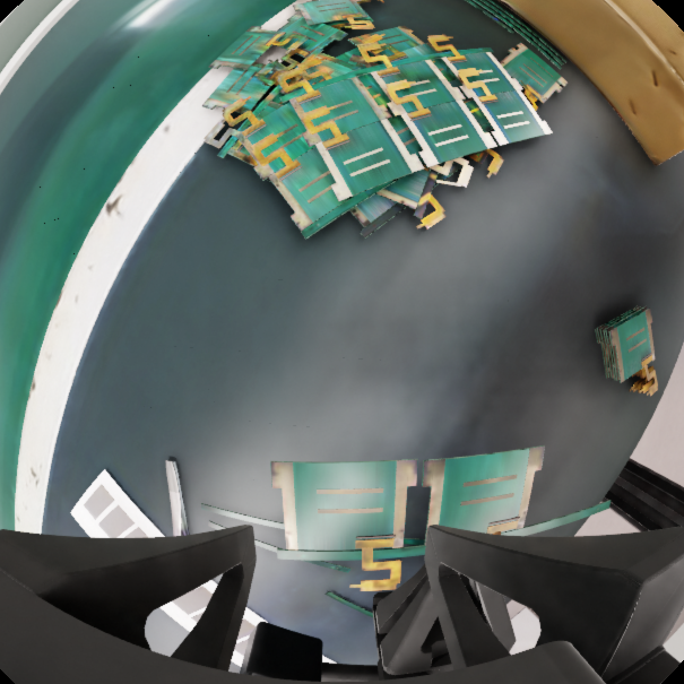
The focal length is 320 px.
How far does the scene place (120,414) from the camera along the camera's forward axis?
0.19 m

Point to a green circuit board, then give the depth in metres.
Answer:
(383, 157), 0.158 metres

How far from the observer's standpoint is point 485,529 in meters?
0.11

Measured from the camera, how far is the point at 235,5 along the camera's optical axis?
17.0 centimetres

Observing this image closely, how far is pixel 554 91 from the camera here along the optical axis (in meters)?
0.16

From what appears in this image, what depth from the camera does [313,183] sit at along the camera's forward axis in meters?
0.16

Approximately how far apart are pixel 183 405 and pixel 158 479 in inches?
2.60

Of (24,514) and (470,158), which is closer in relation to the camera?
(470,158)

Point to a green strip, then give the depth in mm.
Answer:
[511, 533], 109 mm

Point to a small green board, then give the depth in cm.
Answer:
(357, 516), 10.8 cm

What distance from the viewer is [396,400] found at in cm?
18.4

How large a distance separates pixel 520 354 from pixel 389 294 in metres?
0.09

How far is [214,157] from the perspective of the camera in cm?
17.5

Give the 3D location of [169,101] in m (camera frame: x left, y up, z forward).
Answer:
(0.136, 0.192, 0.179)

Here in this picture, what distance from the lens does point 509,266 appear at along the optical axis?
0.18 m

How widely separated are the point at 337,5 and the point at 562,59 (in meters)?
0.20

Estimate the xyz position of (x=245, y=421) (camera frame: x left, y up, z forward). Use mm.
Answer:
(59, -48, 186)

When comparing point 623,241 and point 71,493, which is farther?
point 71,493

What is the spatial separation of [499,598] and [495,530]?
0.04 metres
